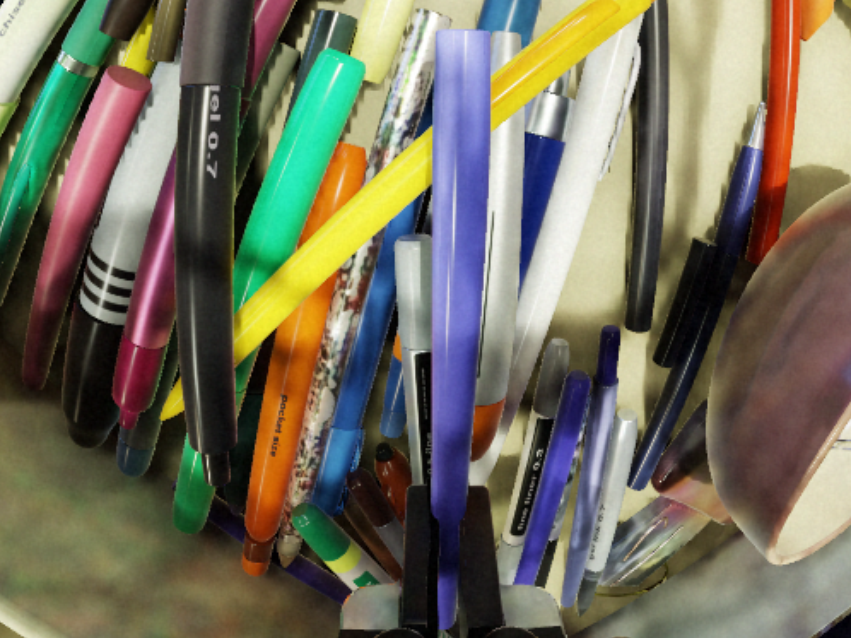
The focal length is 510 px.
[INFO] end effector approach distance the highlighter located at 4,74 (millimetres): 14
[INFO] jaw tip to the speckled pencil located at 320,394 distance (millimetres): 42
[INFO] the orange-red cylinder located at 778,170 distance from fingertips (millimetres): 124
[INFO] the highlighter located at 4,74 offset left or right of the gripper (millimetres; count right as positive): -97
[INFO] end effector tip to the pen located at 590,491 distance (millimetres): 58
